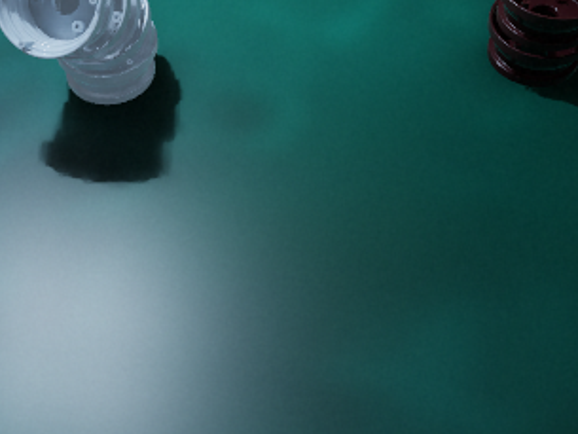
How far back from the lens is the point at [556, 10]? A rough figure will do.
Around 59 centimeters
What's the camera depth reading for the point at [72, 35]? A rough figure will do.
Around 53 centimeters
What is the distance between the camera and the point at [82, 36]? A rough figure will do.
Around 51 centimeters
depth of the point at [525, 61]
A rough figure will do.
Around 58 centimeters
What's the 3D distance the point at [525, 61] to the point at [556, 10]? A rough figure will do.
Around 4 centimeters
